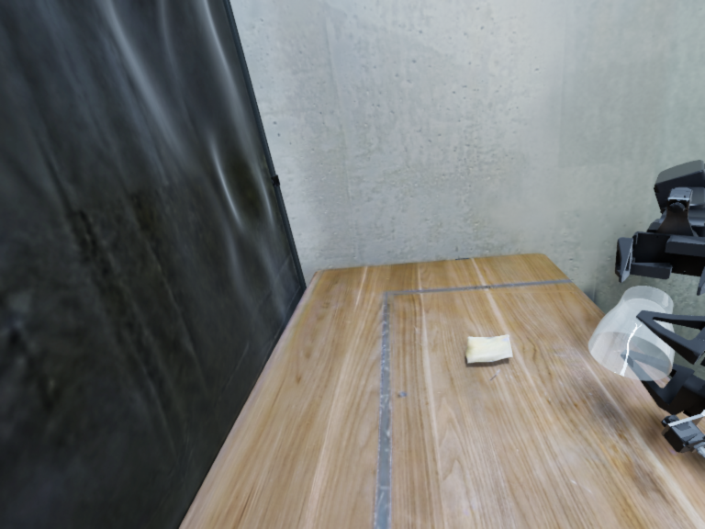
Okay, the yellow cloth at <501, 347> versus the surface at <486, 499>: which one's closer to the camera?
The surface at <486, 499>

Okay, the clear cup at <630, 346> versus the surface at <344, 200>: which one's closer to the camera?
The clear cup at <630, 346>

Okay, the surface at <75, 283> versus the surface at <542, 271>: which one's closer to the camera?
The surface at <75, 283>

